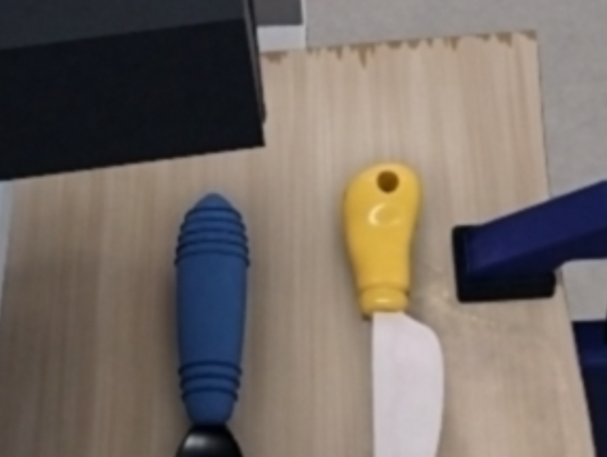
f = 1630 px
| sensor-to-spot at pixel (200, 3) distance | 237 millimeters. |
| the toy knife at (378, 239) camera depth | 536 millimeters. |
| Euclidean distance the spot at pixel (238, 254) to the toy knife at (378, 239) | 46 millimeters. |
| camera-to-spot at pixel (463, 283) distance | 526 millimeters. |
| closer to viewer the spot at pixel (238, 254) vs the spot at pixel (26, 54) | The spot at pixel (26, 54). |
